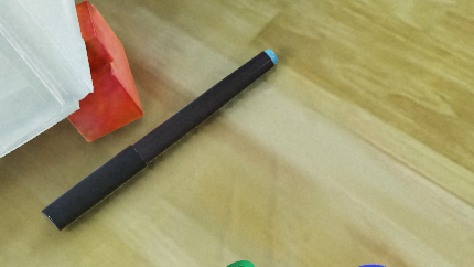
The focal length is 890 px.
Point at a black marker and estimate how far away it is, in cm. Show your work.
Pixel: (235, 82)
Opposite edges: (140, 154), (274, 53)
Apparent span = √((274 − 140)² + (154 − 53)²) = 168 px
True span ≈ 8.5 cm
Depth = focal length × true span ÷ apparent span = 890 × 8.5 ÷ 168 = 45.0 cm
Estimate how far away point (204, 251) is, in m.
0.411
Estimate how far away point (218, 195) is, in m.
0.426
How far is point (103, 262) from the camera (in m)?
0.424
